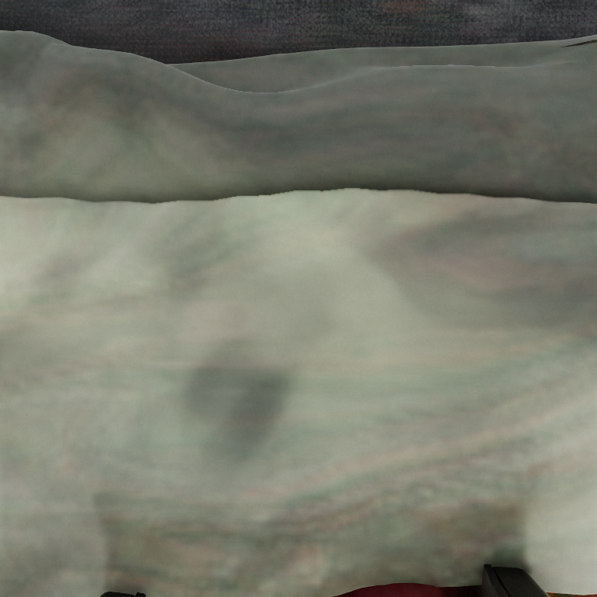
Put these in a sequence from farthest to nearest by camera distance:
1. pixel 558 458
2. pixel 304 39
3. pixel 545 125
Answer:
1. pixel 304 39
2. pixel 545 125
3. pixel 558 458

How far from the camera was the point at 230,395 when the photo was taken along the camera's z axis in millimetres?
73

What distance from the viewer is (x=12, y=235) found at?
8.0 cm

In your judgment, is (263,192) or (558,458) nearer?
(558,458)

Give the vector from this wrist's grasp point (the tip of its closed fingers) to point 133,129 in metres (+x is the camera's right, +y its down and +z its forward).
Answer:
(-0.029, -0.071, 0.006)

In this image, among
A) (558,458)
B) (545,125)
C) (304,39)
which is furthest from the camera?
(304,39)

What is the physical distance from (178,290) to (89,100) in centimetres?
4.5

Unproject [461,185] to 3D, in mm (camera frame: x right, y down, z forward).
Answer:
(23, -16, 89)

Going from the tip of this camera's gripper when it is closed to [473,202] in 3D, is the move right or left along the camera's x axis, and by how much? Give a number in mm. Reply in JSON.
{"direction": "right", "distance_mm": 22}

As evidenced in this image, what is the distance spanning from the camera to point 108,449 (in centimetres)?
7.2

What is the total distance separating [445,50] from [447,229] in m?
0.071

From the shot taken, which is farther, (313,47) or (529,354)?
(313,47)

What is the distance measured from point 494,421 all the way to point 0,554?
0.212 feet

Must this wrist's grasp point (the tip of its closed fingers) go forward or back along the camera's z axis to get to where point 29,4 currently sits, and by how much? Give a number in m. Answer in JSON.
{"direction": "forward", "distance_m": 0.075}

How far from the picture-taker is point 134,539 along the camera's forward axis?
7.5 centimetres

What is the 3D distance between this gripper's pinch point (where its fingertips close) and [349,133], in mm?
70

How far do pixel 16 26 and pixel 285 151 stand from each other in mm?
118

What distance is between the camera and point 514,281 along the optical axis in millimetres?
74

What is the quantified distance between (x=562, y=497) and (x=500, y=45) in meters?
0.098

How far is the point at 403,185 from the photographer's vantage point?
3.58 inches

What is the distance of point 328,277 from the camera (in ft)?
0.261

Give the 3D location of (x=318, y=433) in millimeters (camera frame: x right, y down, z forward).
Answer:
(2, 15, 70)

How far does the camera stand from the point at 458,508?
0.072m

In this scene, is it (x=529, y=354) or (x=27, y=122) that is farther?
(x=27, y=122)

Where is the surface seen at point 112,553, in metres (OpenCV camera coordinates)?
(-0.024, 0.033, 0.080)

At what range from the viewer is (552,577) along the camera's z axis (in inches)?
3.32

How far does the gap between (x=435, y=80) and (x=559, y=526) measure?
70 mm
